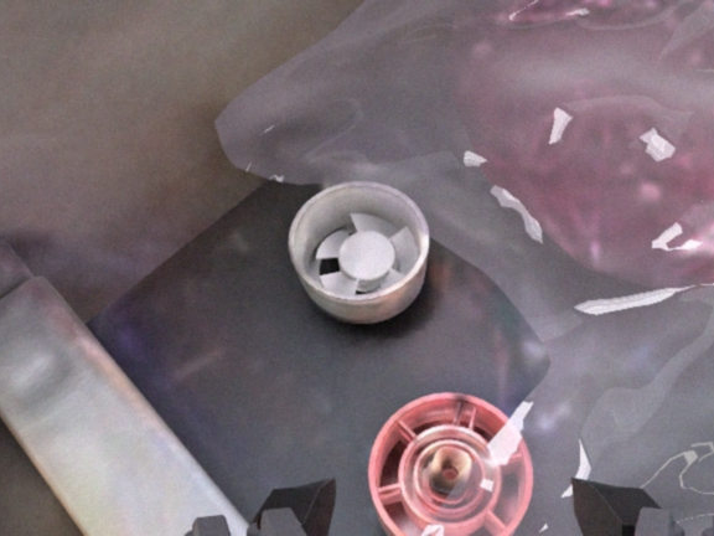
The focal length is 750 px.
Camera distance of the point at (67, 504)? Roughly is fine. Maybe 27 cm.
i need the depth for the point at (96, 424)
Roughly is fine. The point at (96, 424) sits about 28 cm away.
Compute the depth of the point at (32, 458) in camera coordinates. Roughly is fine. 28 cm or so.
How far away from the viewer does the point at (184, 519) sit? Roughly is fine. The camera is 26 cm from the point at (184, 519).
Can you tell how far the point at (109, 486) is from the camera? Roughly is fine. 27 cm from the camera.
Camera-to-point at (355, 292) range? Roughly is fine. I'd say 30 cm.
What is the true 3D distance from the point at (316, 520) to the point at (96, 424)? Roughly is fine. I'd say 12 cm.
Based on this photo, what's the distance between the point at (32, 458) and the point at (184, 519)? Roughly is fine. Estimated: 6 cm.
